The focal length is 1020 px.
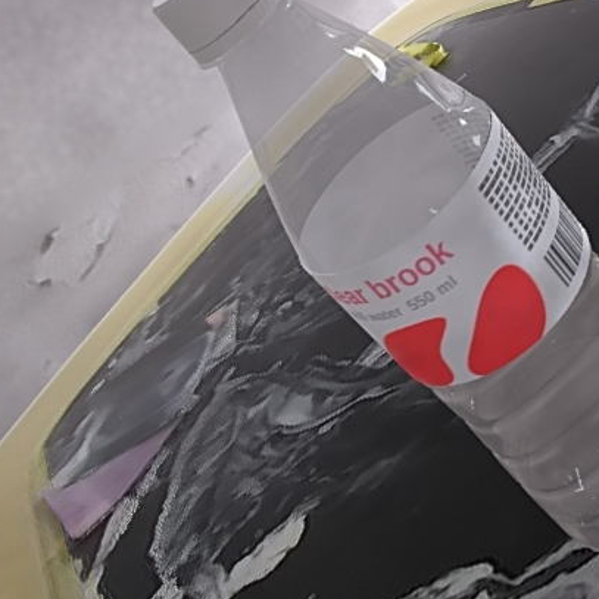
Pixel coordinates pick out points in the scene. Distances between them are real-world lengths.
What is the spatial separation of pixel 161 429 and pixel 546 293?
1.425 ft

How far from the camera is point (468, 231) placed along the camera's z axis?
0.254 m

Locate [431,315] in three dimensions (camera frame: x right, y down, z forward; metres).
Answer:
(0.034, 0.004, 0.264)

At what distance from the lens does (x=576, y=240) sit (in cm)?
27.6

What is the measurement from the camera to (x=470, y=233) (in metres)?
0.254

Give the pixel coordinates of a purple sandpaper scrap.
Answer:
[111,486]

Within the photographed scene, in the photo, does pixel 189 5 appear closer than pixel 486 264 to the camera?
Yes

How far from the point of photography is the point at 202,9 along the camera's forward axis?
0.779ft

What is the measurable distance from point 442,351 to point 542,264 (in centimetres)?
3.4

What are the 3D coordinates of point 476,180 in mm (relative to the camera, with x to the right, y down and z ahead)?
(43, -29, 252)

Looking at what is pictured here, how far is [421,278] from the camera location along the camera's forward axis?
257mm

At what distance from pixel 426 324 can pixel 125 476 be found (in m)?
0.426

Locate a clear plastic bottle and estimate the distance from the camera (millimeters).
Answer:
(542,343), 271 millimeters

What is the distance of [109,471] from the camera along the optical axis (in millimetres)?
678

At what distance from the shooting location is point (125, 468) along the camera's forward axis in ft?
2.168

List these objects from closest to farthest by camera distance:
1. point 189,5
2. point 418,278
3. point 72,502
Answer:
1. point 189,5
2. point 418,278
3. point 72,502

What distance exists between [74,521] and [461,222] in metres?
0.481

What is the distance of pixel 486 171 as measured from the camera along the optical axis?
25.4cm
